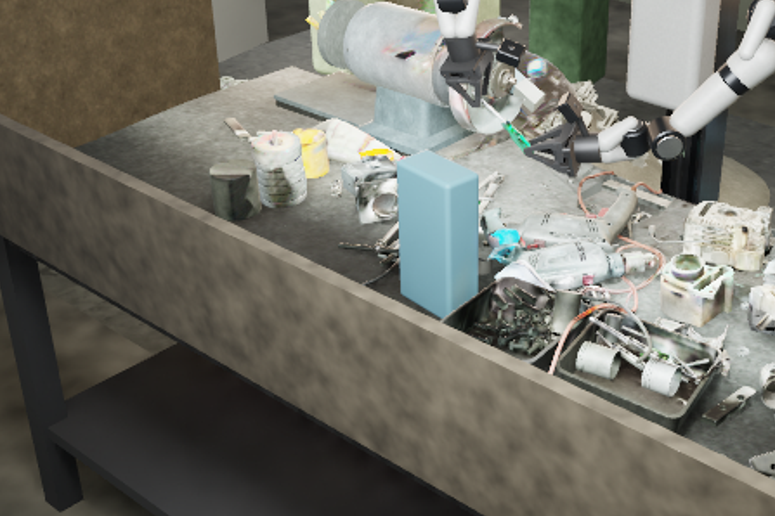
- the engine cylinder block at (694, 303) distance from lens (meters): 1.9
